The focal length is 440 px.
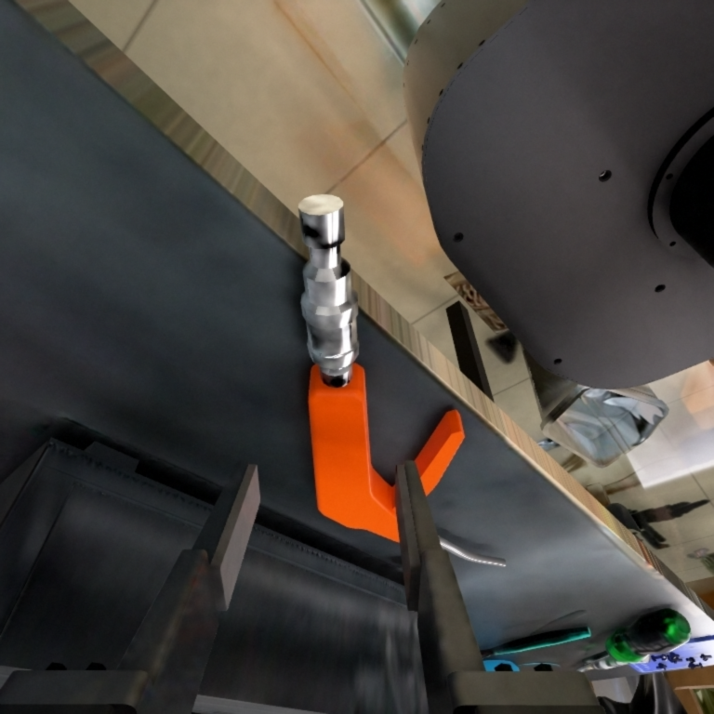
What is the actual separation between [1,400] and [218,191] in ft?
0.526

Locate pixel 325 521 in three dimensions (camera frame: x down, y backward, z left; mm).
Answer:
(111, -299, 21)

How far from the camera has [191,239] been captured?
14.9 centimetres

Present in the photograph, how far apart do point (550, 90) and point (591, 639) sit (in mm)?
598

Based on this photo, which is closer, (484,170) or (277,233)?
(277,233)

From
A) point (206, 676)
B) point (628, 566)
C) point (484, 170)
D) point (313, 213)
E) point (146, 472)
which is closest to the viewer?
point (313, 213)

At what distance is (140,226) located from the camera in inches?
5.74

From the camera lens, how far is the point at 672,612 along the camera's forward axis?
0.420 meters

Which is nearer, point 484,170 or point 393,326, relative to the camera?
point 393,326

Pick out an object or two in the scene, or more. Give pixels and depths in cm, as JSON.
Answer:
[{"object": "orange air blow gun", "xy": [333, 410], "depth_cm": 18.2}]

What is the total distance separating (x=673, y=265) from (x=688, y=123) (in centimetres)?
17.7

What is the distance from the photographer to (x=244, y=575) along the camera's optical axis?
25.5 cm

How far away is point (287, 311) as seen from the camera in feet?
0.562

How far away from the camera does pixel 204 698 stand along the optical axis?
8.45 inches

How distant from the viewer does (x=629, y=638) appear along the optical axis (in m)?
0.456

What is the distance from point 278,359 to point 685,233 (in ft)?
1.618

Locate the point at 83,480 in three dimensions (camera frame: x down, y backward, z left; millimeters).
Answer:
(59, -210, 130)

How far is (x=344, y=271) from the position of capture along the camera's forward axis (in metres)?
0.142
